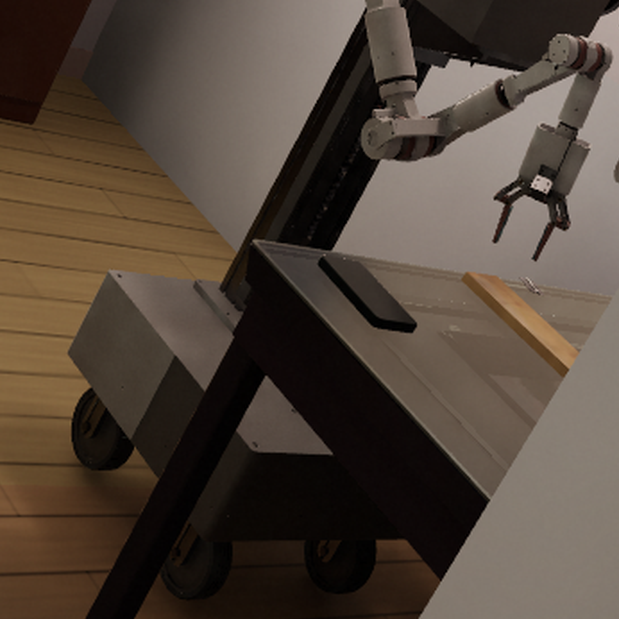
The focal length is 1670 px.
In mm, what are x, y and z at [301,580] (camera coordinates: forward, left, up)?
(3401, 14, -536)

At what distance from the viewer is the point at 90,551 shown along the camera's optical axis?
3.154 meters

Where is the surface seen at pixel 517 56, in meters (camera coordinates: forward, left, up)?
(2.878, -0.362, 0.440)

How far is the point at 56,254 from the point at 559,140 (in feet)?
6.495

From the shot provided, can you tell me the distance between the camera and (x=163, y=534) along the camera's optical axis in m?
2.637

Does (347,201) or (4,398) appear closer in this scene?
(347,201)

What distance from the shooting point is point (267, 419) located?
118.49 inches

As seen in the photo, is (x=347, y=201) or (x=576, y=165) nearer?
(x=576, y=165)

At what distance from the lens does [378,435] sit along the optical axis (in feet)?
7.504

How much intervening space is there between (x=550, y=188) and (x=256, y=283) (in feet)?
1.514

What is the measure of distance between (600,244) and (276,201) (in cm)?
90.1

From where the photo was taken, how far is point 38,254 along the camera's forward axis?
4.134 metres

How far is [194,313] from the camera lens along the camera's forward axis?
3.249 meters

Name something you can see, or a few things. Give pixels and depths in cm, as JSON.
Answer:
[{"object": "long light wooden plank", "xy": [546, 333], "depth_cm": 266.7}, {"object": "black rectangular slab", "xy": [387, 310], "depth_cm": 243.5}]

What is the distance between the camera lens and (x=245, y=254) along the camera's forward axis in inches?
130.51

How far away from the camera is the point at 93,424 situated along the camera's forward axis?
3.314 metres

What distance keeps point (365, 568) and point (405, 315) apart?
38.66 inches
